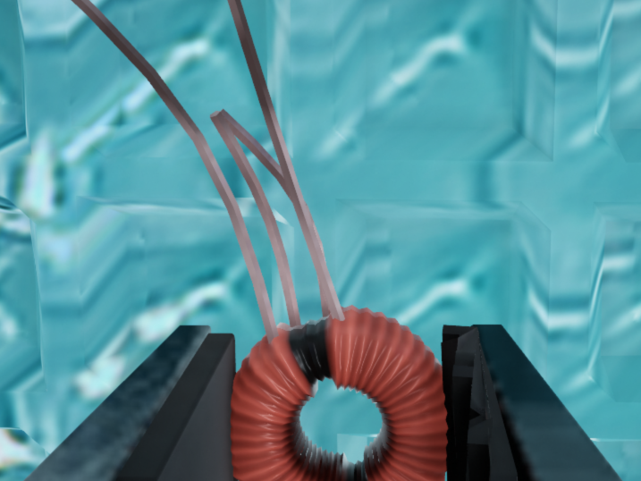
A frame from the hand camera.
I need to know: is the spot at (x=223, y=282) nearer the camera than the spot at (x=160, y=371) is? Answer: no
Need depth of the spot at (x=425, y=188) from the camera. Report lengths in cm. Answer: approx. 13.6 cm
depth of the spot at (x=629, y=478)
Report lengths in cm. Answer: approx. 15.2 cm
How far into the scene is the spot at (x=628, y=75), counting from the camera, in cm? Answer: approx. 14.3 cm
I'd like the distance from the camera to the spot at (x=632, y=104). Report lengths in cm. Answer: approx. 14.3 cm
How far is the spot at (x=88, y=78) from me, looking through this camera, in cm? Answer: approx. 13.9 cm
